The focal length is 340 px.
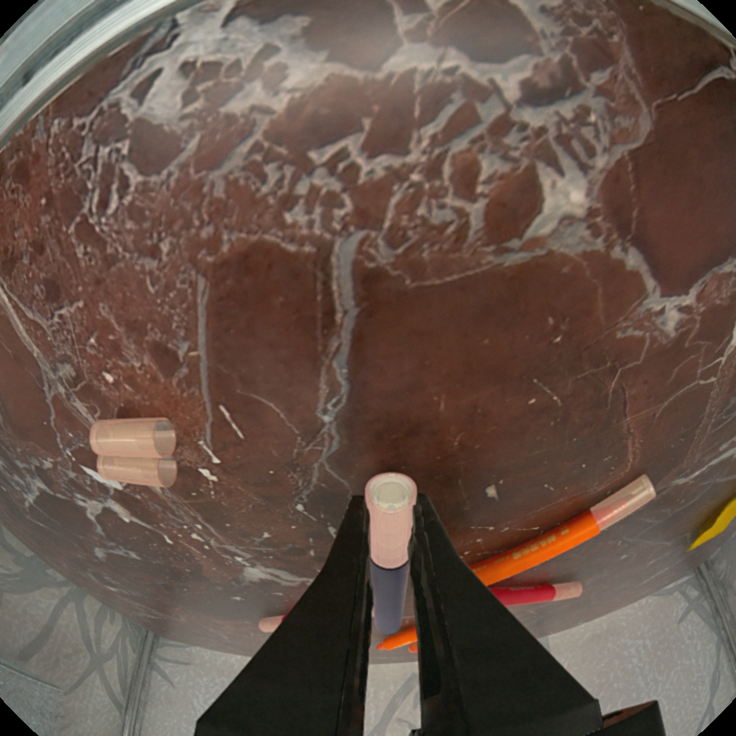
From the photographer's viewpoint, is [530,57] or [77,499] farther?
[77,499]

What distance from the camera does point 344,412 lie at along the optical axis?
4.12 inches

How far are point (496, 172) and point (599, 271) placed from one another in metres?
0.042

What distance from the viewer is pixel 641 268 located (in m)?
0.077

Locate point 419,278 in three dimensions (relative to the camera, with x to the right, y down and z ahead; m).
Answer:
(0.013, -0.022, 0.081)

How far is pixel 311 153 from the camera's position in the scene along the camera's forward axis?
0.064 m

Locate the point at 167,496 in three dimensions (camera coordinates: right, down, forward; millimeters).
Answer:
(-96, 62, 135)

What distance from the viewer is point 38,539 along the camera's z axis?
0.222 meters

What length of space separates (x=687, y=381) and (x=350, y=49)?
0.168 m

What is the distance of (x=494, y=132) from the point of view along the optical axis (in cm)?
6.1

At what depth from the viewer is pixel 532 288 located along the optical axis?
82mm

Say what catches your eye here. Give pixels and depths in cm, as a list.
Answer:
- yellow toy shovel [722,521]: 20.6 cm
- orange pen [535,551]: 14.8 cm

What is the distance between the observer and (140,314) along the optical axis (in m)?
0.085

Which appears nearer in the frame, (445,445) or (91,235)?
(91,235)

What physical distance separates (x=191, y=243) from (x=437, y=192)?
6.2 cm

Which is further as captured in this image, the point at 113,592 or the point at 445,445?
the point at 113,592

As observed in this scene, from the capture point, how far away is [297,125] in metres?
0.060
